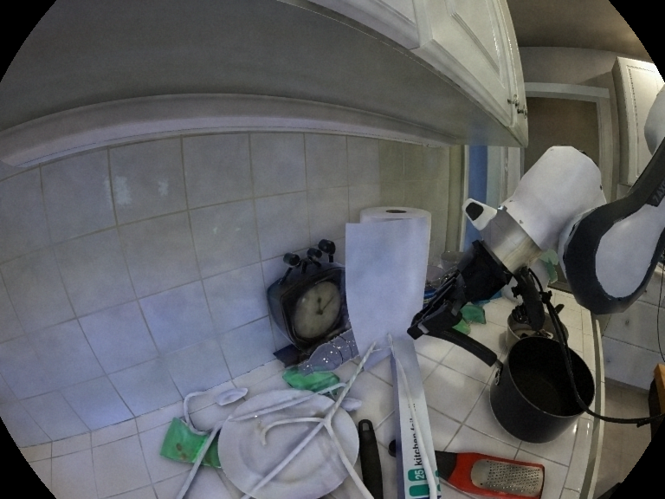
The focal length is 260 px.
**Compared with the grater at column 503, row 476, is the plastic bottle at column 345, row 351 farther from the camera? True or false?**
True

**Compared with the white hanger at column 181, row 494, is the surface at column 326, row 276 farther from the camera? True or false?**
True

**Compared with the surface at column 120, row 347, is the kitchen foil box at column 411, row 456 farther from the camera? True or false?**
False

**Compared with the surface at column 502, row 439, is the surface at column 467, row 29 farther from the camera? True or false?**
False

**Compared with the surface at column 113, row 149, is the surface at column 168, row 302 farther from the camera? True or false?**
True

